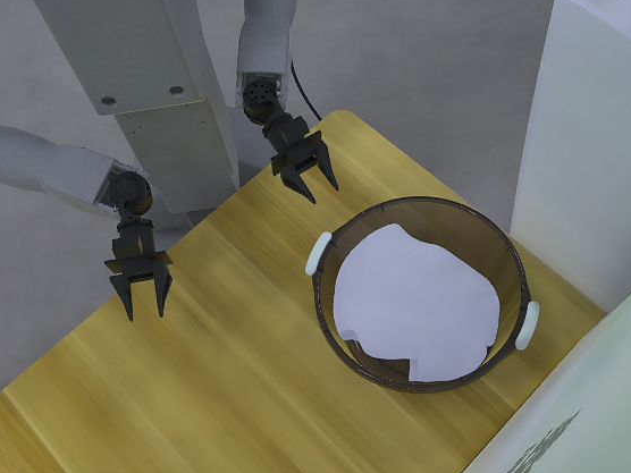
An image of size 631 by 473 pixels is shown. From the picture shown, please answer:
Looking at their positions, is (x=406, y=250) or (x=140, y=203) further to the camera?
(x=406, y=250)

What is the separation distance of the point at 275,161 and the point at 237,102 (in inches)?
5.60

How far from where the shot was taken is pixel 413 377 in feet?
4.83

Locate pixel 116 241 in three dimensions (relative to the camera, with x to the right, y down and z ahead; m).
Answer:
(-0.315, 0.007, 1.309)

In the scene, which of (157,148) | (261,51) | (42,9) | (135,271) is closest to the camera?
(42,9)

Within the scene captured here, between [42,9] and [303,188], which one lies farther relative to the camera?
[303,188]

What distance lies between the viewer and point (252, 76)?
1.56 metres

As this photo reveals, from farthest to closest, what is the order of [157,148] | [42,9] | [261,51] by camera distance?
[157,148] → [261,51] → [42,9]

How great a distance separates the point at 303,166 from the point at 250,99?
0.15 meters

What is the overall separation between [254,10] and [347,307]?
57.4 centimetres

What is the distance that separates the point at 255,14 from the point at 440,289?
0.61 m

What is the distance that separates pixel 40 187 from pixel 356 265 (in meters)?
0.58

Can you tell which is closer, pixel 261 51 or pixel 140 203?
pixel 140 203

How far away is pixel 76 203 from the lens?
1.45 m

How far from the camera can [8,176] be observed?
147.0cm

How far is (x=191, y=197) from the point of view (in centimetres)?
184.5

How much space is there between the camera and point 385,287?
150.3 centimetres

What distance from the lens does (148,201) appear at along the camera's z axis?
1438 mm

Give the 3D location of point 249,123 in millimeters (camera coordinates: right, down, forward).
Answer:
(-176, -300, 2184)

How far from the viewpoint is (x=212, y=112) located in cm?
159.5

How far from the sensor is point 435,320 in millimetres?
1495

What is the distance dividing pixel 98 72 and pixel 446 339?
29.91 inches

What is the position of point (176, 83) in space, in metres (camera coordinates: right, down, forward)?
(-0.237, -0.261, 1.407)
